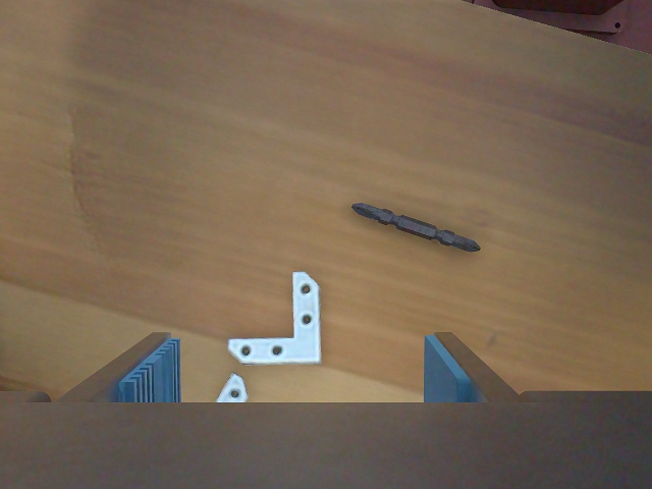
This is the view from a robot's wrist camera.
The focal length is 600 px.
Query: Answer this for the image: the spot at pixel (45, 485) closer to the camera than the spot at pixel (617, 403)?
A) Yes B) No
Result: A) Yes
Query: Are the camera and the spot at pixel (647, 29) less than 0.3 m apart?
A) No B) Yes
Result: A) No
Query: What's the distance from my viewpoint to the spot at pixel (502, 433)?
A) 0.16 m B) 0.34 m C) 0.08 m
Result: C) 0.08 m
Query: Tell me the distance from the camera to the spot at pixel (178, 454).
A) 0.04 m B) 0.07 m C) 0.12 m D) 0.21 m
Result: B) 0.07 m
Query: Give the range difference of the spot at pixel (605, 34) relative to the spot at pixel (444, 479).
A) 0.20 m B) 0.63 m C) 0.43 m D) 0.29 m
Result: B) 0.63 m
